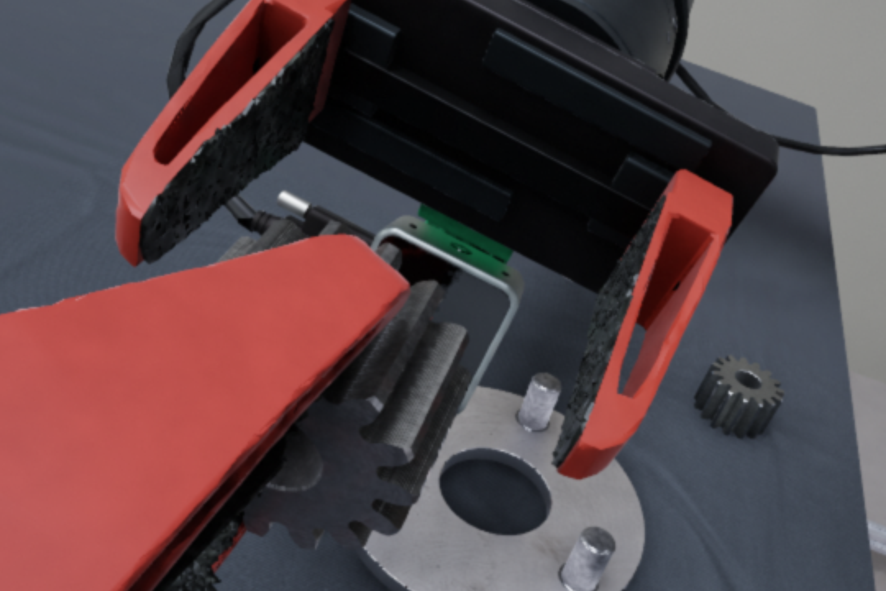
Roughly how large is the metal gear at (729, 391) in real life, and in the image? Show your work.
Real span ~ 4.2 cm
Endpoints: (704, 377), (772, 417)
Span in the image = sqrt((772 - 704)**2 + (417 - 377)**2) = 79 px
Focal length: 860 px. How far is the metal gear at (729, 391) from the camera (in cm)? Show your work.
Distance from the camera = focal length * real span / span in the image = 860 * 4.2 / 79 = 45.7 cm
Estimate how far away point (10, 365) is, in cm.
6.8
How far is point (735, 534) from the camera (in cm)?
40.7
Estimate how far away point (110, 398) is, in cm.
7.0
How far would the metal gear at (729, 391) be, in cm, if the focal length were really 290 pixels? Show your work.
Distance from the camera = focal length * real span / span in the image = 290 * 4.2 / 79 = 15.4 cm
